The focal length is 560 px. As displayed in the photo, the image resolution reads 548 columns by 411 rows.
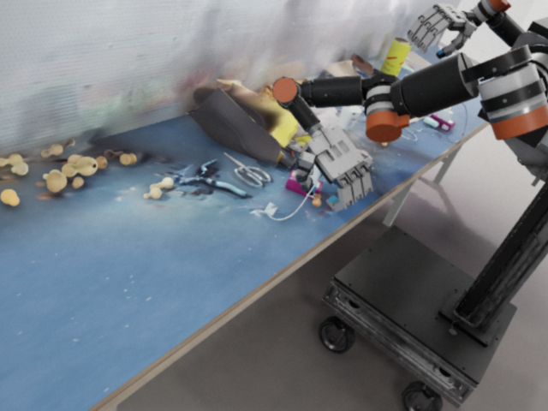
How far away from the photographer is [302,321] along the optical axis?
7.326 feet

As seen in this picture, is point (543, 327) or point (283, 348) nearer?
point (283, 348)

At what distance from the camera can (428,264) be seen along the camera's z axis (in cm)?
214.6

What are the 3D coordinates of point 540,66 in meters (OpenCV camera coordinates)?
(0.609, -0.318, 1.268)

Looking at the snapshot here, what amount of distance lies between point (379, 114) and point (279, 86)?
0.887 ft

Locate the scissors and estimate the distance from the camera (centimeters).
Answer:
(251, 172), 153.5 centimeters

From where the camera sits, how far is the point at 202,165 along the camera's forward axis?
4.824ft

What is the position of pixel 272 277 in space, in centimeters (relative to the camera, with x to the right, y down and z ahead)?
(-0.3, 15.8, 123.2)

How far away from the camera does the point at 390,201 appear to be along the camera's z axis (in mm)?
3227

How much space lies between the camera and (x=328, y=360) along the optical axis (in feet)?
6.935

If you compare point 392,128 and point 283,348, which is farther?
point 283,348

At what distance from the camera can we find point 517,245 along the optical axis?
1700mm

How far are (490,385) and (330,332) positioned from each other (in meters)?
0.760

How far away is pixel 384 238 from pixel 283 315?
50.1cm

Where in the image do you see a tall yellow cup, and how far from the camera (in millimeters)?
[392, 63], 2516 millimeters

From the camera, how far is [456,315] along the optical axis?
1.866 meters

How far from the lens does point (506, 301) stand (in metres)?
1.809

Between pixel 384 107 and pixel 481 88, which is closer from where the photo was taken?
pixel 481 88

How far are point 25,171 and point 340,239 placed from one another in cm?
178.1
